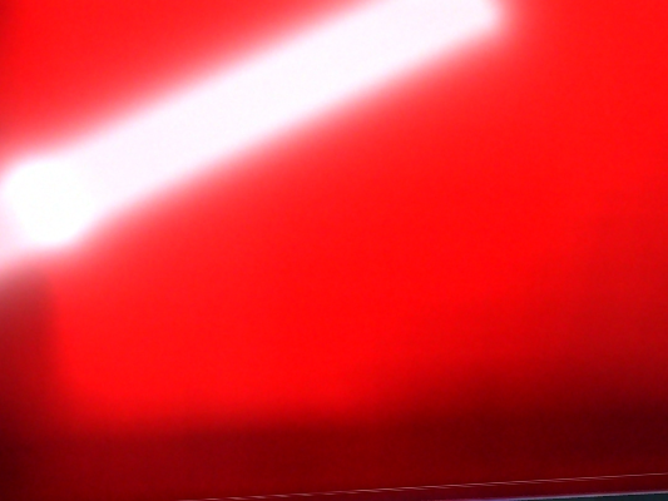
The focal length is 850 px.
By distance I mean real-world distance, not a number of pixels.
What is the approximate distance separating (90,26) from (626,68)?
0.069 feet

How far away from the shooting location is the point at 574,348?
3.2cm

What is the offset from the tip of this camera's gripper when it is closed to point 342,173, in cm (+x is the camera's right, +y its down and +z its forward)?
(-0.6, -0.3, -3.9)

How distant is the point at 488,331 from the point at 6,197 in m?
0.019

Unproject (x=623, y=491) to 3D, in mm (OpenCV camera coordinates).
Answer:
(11, 9, 33)

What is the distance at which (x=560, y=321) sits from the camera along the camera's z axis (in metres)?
0.032

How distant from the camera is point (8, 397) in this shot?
0.110ft

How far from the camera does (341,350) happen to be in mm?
33

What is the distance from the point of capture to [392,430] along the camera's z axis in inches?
1.28

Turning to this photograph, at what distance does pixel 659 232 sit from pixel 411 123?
0.010 metres

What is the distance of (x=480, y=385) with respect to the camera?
1.28 inches

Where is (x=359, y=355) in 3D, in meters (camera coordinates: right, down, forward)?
(0.001, 0.004, 0.033)

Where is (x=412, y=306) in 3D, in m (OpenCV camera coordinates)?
(0.003, 0.002, 0.033)

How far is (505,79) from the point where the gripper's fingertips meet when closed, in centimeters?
4.0

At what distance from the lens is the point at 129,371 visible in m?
0.033

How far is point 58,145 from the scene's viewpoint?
3.4cm

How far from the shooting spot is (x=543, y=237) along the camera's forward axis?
0.033m

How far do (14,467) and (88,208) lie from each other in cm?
1.0
